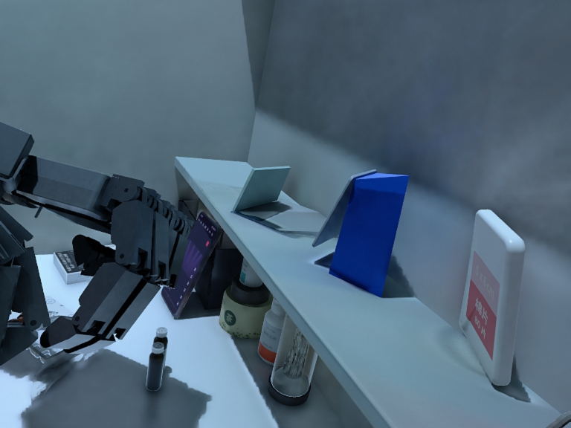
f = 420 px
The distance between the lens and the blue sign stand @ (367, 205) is 43.0 centimeters.
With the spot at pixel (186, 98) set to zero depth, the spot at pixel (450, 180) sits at -34.7 centimeters.
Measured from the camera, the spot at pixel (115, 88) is 70.7 centimeters away.
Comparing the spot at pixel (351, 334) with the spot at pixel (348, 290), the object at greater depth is the spot at pixel (348, 290).
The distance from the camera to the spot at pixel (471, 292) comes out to 37.8 centimeters.
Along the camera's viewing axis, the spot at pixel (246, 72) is 79.4 centimeters out.
